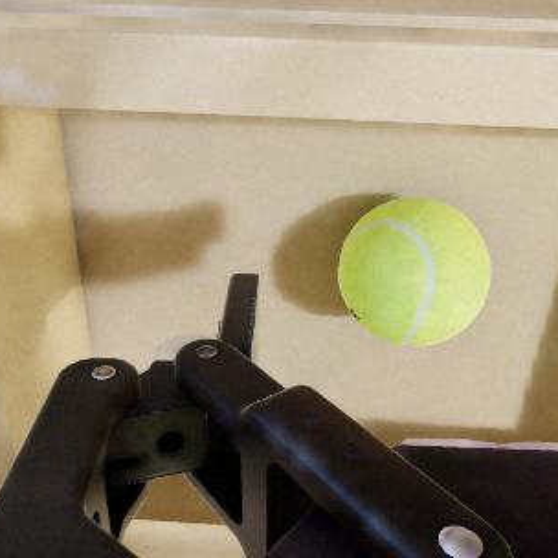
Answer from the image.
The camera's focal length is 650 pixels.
[request] is the yellow green ball seen at <391, 268> thinner than 10 cm across
Yes or no?
[reply] yes
[request] Say the depth of the yellow green ball seen at <391, 268>. Give it in centimetres. Leave out the unit.
[reply] 26.2
